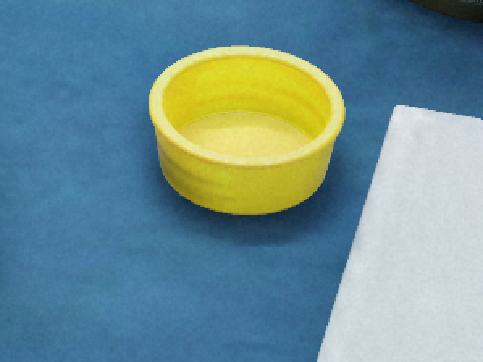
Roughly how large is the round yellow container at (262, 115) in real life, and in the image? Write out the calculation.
True size ≈ 4.4 cm
Edges: (155, 130), (339, 130)
Size in the image = 339 - 155 = 184 px
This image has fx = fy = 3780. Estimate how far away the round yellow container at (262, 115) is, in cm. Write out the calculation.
Distance = focal length · true size / size in the image = 3780 · 4.4 / 184 = 90.4 cm
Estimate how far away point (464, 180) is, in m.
0.825
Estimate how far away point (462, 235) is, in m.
0.809
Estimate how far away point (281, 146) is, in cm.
93.5
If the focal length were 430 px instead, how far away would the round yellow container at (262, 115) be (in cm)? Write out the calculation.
Distance = focal length · true size / size in the image = 430 · 4.4 / 184 = 10.3 cm
